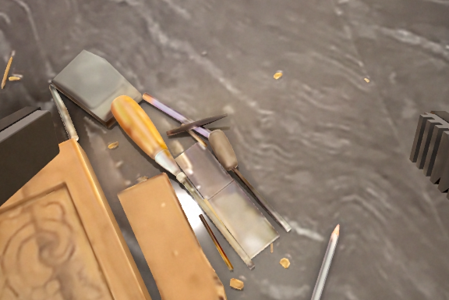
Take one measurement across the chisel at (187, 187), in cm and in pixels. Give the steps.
Actual span ≈ 24.2 cm
Edge pixels: (116, 98), (251, 268)
Span in pixels = sqrt((251 - 116)^2 + (268 - 98)^2) = 217 px
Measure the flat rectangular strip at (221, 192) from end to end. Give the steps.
Actual span ≈ 14.4 cm
Edge pixels: (187, 149), (265, 247)
Span in pixels = sqrt((265 - 187)^2 + (247 - 149)^2) = 125 px
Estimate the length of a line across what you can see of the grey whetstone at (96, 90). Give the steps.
Actual span ≈ 6.4 cm
Edge pixels: (81, 107), (116, 70)
Span in pixels = sqrt((116 - 81)^2 + (107 - 70)^2) = 51 px
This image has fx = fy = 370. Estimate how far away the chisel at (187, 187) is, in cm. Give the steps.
Depth = focal length * actual span / span in pixels = 370 * 24.2 / 217 = 41.3 cm
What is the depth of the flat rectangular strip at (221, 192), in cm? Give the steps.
Depth = focal length * actual span / span in pixels = 370 * 14.4 / 125 = 42.6 cm
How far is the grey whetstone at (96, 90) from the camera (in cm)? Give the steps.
Depth = focal length * actual span / span in pixels = 370 * 6.4 / 51 = 46.4 cm
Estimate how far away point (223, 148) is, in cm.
41.3
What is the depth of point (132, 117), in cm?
41.6
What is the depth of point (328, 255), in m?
0.380
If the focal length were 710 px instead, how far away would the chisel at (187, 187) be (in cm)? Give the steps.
Depth = focal length * actual span / span in pixels = 710 * 24.2 / 217 = 79.2 cm
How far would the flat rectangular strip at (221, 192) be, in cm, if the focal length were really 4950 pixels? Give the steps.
Depth = focal length * actual span / span in pixels = 4950 * 14.4 / 125 = 570.2 cm
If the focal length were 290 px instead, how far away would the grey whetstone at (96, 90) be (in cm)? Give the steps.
Depth = focal length * actual span / span in pixels = 290 * 6.4 / 51 = 36.4 cm
